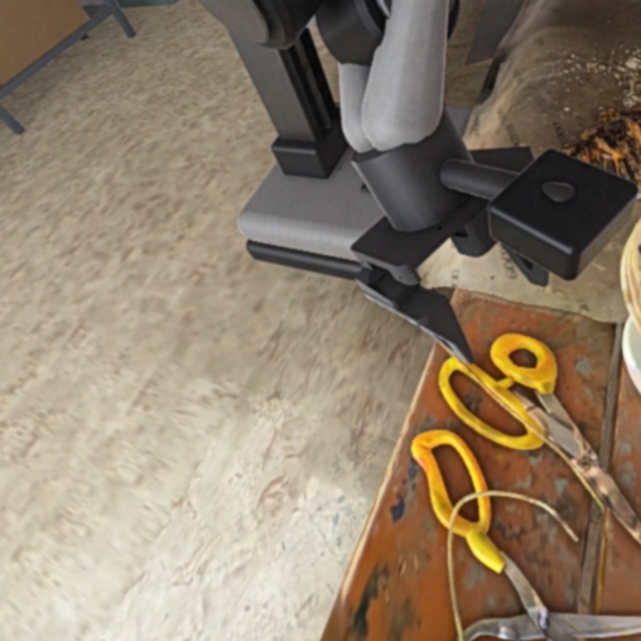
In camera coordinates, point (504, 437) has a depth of 33.1 centimetres.
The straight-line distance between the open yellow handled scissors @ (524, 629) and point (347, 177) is 87.5 centimetres.
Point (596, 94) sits 47.8 centimetres from the camera.
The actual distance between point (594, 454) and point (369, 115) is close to 28.1 centimetres.
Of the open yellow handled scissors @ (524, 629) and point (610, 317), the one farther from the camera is point (610, 317).
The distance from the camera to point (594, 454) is 30.8 centimetres.
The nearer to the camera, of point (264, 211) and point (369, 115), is point (369, 115).
